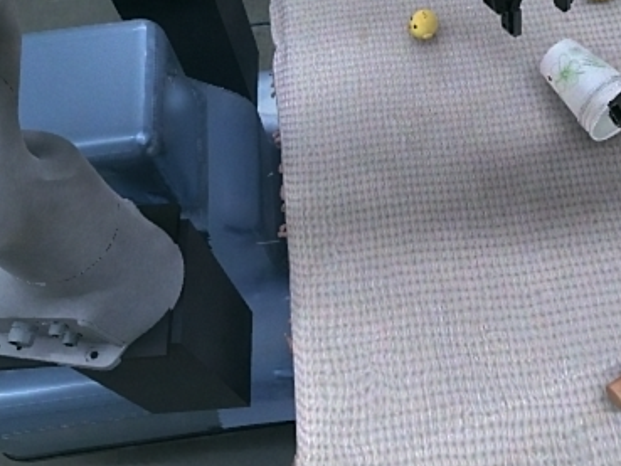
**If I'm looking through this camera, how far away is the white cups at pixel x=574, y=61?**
Its depth is about 75.6 centimeters.

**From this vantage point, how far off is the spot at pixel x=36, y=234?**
Around 55.3 centimeters.

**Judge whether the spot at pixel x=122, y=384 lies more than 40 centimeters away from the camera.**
Yes

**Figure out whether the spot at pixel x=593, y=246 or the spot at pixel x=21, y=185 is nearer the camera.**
The spot at pixel x=21, y=185 is nearer.

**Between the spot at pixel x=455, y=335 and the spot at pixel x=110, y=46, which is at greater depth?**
I think the spot at pixel x=110, y=46.

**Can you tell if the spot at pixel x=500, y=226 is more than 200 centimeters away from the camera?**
No

